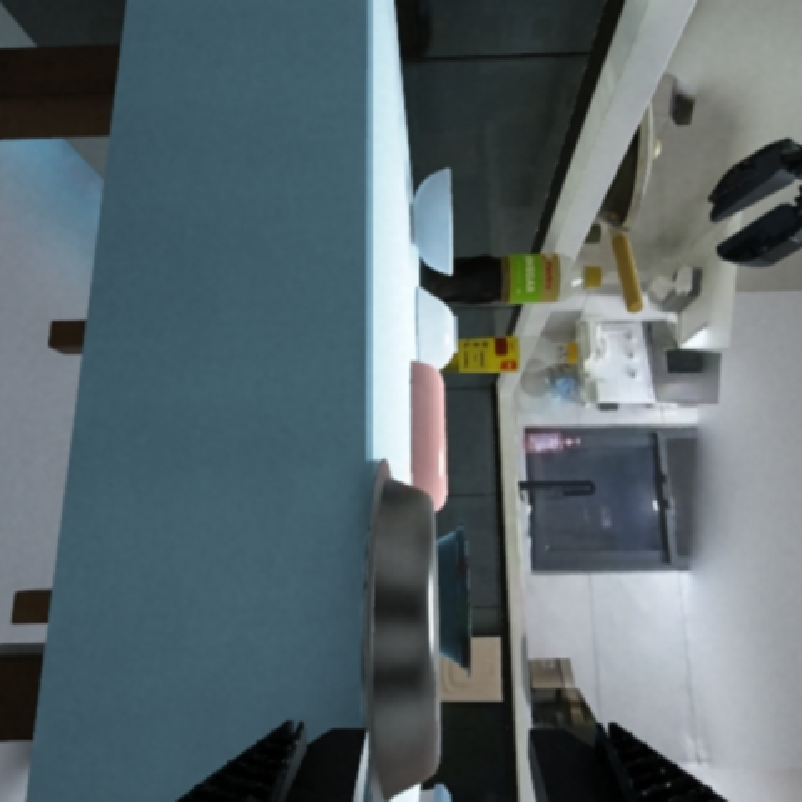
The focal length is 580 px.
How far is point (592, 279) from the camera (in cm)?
77.9
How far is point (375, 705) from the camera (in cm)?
16.1
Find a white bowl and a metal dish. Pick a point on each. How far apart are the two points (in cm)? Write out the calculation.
White bowl: pixel (436, 191), depth ≈ 52.6 cm
Metal dish: pixel (395, 572), depth ≈ 17.4 cm
Difference in the image plane ≈ 24.1 cm
Depth difference = 52.6 − 17.4 = 35.2 cm
Total distance = √(difference in the image plane² + depth difference²) = √(24.1² + 35.2²) = 42.7 cm
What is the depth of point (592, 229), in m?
1.721
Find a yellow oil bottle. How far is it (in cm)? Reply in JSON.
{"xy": [532, 351], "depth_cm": 73.6}
